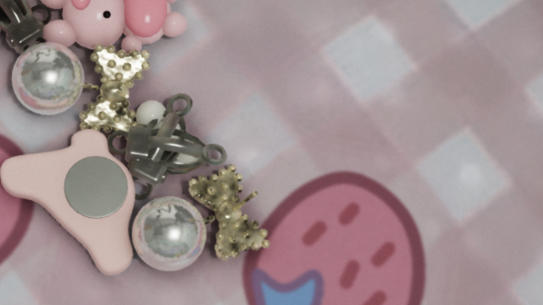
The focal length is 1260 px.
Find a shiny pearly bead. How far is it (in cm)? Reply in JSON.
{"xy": [172, 241], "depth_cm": 18.9}
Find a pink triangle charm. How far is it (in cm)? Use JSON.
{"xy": [66, 174], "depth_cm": 19.8}
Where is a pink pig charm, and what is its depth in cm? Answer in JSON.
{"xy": [86, 2], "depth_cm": 20.1}
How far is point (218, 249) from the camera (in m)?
0.196
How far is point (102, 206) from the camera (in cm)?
19.6
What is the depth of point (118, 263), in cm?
19.5
